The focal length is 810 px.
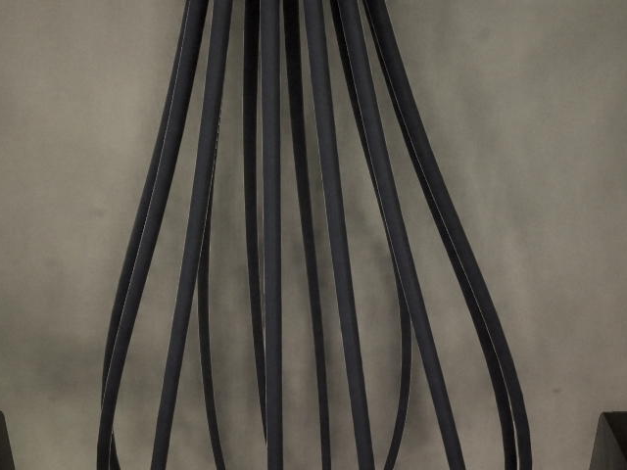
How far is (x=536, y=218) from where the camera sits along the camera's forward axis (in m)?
0.123

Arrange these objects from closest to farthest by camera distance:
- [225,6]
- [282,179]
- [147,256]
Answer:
[225,6], [147,256], [282,179]

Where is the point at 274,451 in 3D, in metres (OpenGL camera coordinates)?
(-0.004, -0.024, -0.089)

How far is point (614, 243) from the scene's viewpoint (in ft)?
0.416

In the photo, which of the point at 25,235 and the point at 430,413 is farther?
the point at 430,413

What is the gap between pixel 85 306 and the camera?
0.132 meters

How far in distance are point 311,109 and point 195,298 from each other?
0.040m

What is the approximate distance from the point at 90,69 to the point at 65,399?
68mm

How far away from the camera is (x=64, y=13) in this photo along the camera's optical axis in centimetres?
10.1

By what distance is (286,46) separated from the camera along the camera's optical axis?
0.093 m

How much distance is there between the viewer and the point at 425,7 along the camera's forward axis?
3.99 inches

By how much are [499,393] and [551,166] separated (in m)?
0.033

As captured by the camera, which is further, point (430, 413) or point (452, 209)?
point (430, 413)

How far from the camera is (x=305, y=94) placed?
10.9cm

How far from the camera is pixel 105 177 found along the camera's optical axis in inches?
4.57

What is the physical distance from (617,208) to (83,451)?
0.350ft

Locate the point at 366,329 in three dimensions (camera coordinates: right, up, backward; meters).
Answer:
(0.009, -0.016, -0.137)
